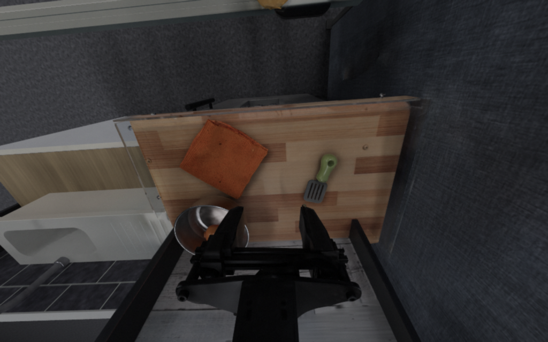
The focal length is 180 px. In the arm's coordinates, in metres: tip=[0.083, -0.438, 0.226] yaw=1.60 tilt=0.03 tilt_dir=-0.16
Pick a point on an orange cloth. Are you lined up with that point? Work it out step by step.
Orange cloth: at (221, 163)
Where the gripper would land: (273, 157)
Gap right in the picture: about -0.079 m
Gap up in the picture: about -0.007 m
Picture right, in the arm's axes = (cos(yaw), sin(yaw)) = (cos(1.60), sin(1.60)) = (-0.029, 1.000)
Picture up, in the arm's axes = (-sin(yaw), cos(yaw)) = (-1.000, -0.029)
Move = gap right * picture right + gap up * picture up = -0.079 * (-0.029, 1.000) + (-0.007) * (-1.000, -0.029) = (0.009, -0.079) m
New position = tip + move = (0.083, -0.438) + (0.009, -0.079) = (0.092, -0.517) m
Length of the move = sqrt(0.009^2 + (-0.079)^2) = 0.080 m
Lined up (within 0.02 m)? 0.080 >= 0.02, so no
